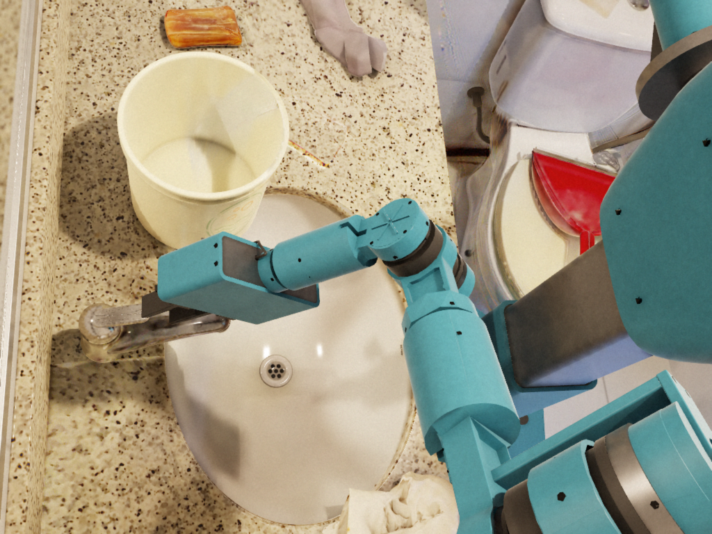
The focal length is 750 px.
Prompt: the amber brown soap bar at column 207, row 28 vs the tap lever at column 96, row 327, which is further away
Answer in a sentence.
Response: The amber brown soap bar, it's more distant.

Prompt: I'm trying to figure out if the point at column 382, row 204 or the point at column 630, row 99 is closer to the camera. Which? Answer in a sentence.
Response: The point at column 382, row 204 is closer to the camera.

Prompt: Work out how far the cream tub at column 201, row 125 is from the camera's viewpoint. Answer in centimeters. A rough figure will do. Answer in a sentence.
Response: It's about 102 centimeters away.

